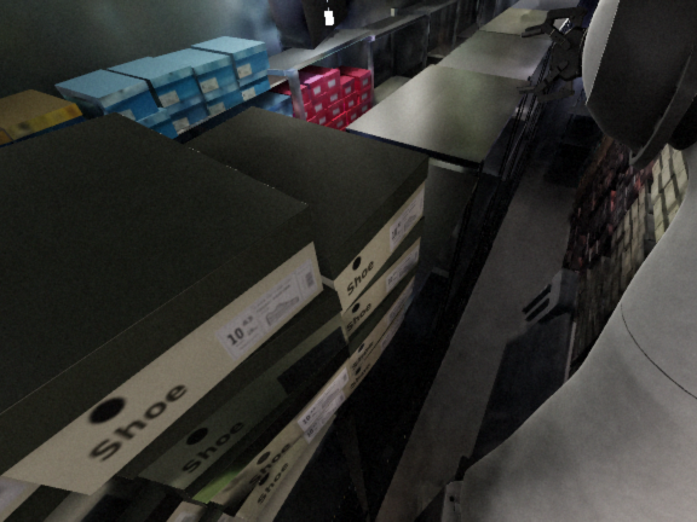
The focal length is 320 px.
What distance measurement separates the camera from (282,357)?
33.8 centimetres

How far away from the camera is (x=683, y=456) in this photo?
0.448ft

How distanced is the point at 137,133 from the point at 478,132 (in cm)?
127.2

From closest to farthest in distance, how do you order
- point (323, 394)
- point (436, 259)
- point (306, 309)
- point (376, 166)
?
point (306, 309), point (376, 166), point (323, 394), point (436, 259)

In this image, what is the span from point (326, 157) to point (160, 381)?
32.0 cm

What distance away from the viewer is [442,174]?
3.851 ft

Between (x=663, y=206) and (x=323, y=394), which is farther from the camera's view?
(x=663, y=206)

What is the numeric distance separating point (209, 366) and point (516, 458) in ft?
0.823

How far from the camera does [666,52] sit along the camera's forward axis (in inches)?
4.86

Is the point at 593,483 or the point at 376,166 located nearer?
the point at 593,483

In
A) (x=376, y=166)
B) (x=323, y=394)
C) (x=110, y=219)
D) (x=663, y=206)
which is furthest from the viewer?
(x=663, y=206)

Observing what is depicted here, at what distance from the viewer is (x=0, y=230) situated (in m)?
0.276

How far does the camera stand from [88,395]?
0.203 m

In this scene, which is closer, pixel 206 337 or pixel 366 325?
pixel 206 337

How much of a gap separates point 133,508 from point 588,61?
0.500 m

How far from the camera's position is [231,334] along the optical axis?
0.900 feet

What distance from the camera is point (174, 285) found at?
0.221 meters

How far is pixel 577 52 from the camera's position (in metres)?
0.528

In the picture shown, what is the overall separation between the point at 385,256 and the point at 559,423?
26.9 cm

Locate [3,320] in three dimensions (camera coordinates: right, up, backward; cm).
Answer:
(-20.5, -3.6, -21.3)

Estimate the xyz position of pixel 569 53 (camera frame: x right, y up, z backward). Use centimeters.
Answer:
(39.6, 37.0, -53.8)

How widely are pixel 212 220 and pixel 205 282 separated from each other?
0.061 m

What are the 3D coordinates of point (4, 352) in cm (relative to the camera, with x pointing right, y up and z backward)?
(-18.9, -5.1, -19.7)
